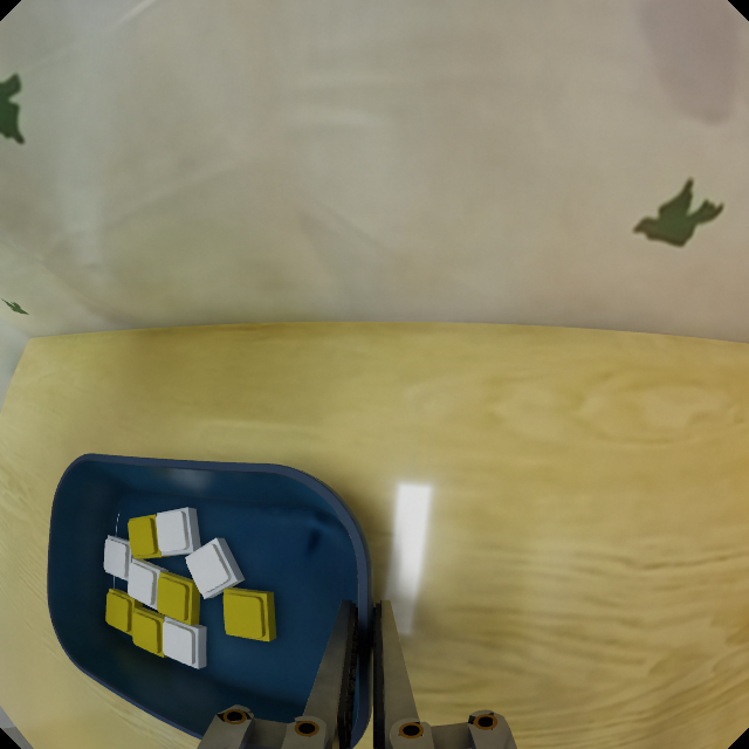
- How far forward along the gripper's pointing direction does the yellow brick at (142,627) sit relative to the gripper's fingertips?
- About 0.044 m.
- What horizontal-and-vertical displacement aligns the gripper with the yellow brick at (142,627)?
- 0.160 m left, then 0.063 m down.
- Question for the scene: gripper goes 0.12 m ahead in its facing direction — is the white brick at (116,557) still beyond it?
- No.
